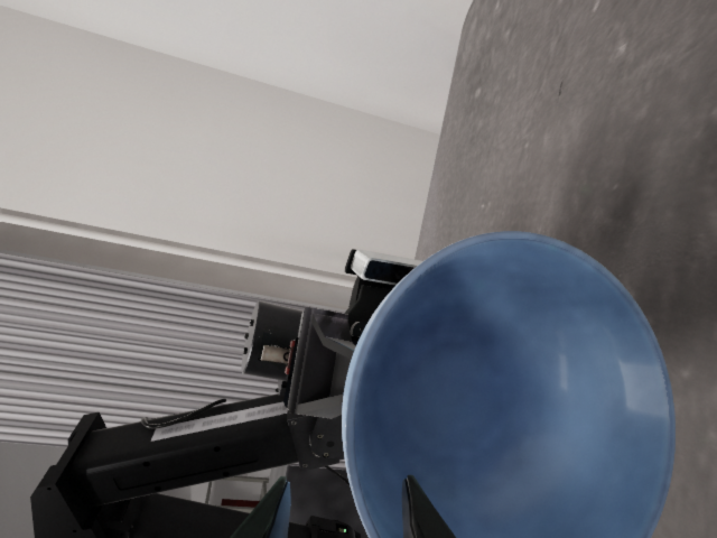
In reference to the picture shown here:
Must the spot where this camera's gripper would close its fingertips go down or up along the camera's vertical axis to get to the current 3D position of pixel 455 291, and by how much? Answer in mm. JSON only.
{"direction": "up", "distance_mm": 51}

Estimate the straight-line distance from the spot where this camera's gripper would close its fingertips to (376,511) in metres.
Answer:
0.044

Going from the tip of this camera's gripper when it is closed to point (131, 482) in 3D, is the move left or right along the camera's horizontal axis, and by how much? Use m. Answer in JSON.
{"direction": "left", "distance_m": 0.196}

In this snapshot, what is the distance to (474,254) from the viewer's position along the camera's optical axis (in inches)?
6.75

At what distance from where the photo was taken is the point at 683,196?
0.300 meters

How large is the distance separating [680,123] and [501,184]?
0.229 meters

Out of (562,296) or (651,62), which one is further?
(651,62)

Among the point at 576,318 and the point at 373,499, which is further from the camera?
the point at 576,318

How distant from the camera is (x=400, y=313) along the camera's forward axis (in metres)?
0.184

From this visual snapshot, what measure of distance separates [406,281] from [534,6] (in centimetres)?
55.6

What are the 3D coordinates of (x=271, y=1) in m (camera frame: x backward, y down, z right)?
(-0.897, -0.555, -0.180)

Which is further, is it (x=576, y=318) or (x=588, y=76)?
(x=588, y=76)

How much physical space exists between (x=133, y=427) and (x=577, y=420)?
377mm

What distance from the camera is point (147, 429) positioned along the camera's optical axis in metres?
0.395

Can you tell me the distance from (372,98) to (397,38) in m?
0.369

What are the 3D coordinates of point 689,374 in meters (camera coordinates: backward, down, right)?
(-0.273, 0.067, 0.209)

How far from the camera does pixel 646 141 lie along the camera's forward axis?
0.339 metres

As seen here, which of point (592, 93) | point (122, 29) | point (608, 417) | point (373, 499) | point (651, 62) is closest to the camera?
point (373, 499)

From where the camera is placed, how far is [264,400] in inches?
16.11

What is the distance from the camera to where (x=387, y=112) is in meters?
1.406

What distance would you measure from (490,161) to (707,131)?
0.291 metres

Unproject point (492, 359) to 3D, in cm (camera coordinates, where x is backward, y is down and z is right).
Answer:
(-20.9, 4.4, 6.5)

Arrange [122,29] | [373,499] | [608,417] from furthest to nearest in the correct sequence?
[122,29] → [608,417] → [373,499]

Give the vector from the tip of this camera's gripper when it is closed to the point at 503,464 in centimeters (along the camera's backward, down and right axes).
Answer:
(-8.3, 2.9, 7.0)

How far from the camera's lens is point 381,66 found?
3.573 ft

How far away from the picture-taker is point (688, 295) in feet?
0.931

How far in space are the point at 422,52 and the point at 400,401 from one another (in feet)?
3.164
